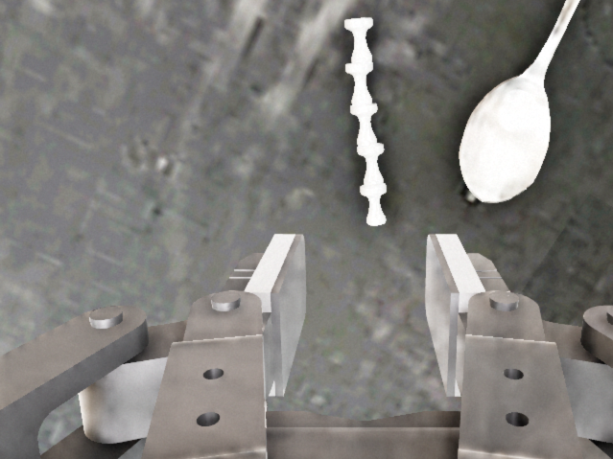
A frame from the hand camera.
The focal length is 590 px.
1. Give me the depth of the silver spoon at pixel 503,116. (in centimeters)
Roughly 23 cm from the viewpoint.
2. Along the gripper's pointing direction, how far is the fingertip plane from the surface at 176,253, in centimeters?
It's 10 cm.
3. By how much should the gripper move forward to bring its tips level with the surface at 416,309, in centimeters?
About 10 cm, forward only.
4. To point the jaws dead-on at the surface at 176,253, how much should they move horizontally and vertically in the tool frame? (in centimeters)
The alignment correction needed for the surface at 176,253 in gripper coordinates is 8 cm left and 3 cm down.
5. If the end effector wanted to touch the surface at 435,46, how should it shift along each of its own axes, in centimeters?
Go 3 cm right, 5 cm up and 10 cm forward.
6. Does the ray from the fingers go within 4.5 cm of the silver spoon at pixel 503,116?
No
